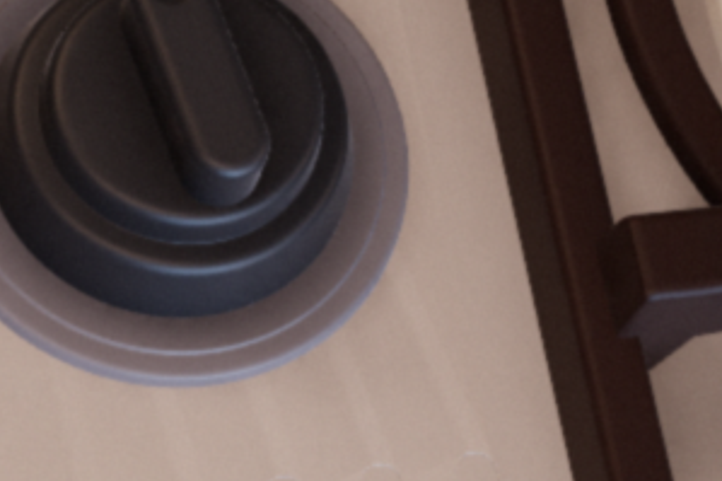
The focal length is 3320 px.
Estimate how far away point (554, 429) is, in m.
0.33
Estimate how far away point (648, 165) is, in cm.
34.4
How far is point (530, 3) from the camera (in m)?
0.34
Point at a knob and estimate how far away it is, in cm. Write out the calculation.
Location: (191, 76)
Endpoints: (42, 12), (302, 272)
Size in the image = sqrt((302 - 42)**2 + (272 - 12)**2) = 368 px
True size ~ 3.6 cm
Depth = focal length * true size / size in the image = 3320 * 3.6 / 368 = 32.5 cm
